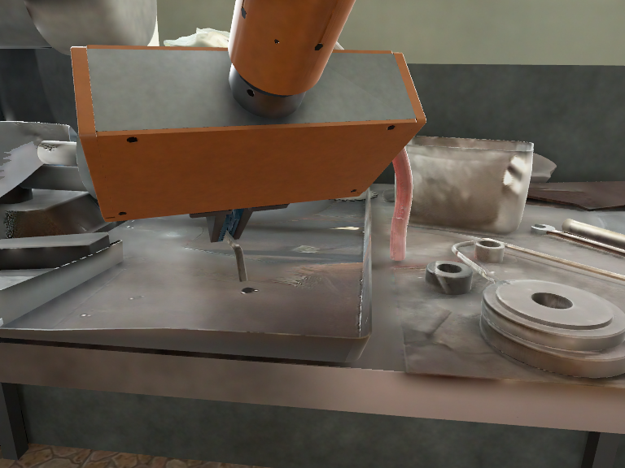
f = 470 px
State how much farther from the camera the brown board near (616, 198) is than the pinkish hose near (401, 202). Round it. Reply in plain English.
From the viewpoint, the brown board near (616, 198) is farther than the pinkish hose near (401, 202) by approximately 11in.
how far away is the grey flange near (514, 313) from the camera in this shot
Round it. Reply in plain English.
Along the camera's viewing axis, the grey flange near (514, 313) is 13in out.
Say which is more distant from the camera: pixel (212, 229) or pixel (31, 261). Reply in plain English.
Between pixel (212, 229) and pixel (31, 261), the greater distance from the camera belongs to pixel (31, 261).
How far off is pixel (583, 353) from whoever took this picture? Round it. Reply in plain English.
The camera sees pixel (583, 353) at a depth of 12in.
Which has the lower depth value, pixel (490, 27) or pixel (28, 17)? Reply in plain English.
Pixel (490, 27) and pixel (28, 17) differ in depth, and the closer of them is pixel (28, 17).
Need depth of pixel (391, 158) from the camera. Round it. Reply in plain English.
Seen from the camera, pixel (391, 158) lies at a depth of 10in.
